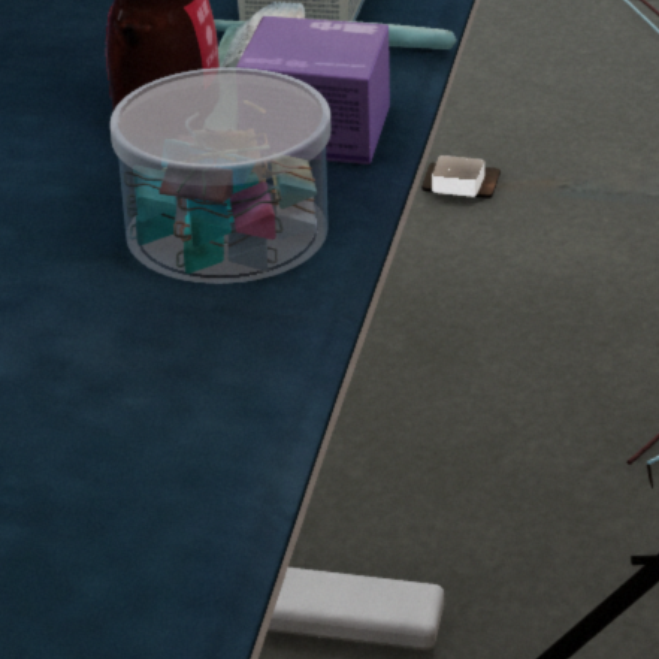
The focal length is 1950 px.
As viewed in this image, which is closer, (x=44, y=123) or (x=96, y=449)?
(x=96, y=449)

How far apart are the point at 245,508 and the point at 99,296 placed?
0.563ft

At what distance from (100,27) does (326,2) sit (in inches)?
5.36

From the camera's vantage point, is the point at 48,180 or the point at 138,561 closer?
the point at 138,561

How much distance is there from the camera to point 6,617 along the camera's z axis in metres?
0.708

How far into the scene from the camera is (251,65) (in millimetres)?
971

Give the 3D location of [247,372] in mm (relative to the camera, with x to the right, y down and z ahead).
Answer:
(-35, 19, 834)

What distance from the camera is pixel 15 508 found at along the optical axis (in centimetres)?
76.0

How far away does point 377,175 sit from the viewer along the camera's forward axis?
3.201 ft

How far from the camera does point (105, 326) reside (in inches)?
34.12

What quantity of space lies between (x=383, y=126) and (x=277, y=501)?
0.314 m

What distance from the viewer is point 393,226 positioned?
0.941m

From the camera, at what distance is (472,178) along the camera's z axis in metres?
2.513

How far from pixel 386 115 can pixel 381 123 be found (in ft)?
0.050

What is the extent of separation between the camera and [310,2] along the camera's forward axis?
1098 mm

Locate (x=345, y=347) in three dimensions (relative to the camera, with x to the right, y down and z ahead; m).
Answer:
(0.007, 0.008, 0.854)

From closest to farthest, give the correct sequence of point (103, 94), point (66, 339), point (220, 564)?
1. point (220, 564)
2. point (66, 339)
3. point (103, 94)
